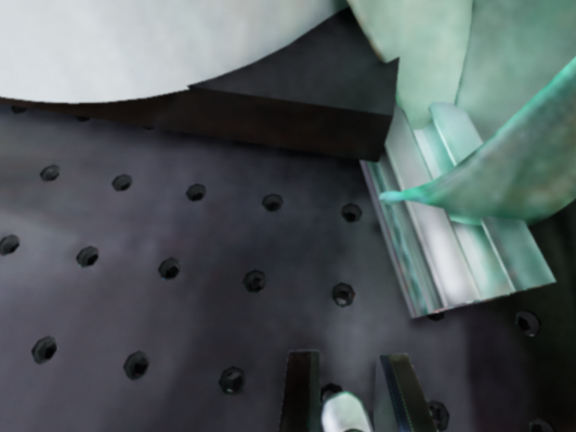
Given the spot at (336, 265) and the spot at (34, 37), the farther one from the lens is the spot at (336, 265).
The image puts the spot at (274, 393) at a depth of 87 mm.
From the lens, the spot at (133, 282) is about 101 mm away.
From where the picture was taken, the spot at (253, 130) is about 88 mm away.
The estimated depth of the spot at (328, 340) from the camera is 90 mm.
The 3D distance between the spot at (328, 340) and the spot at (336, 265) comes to 20 mm.
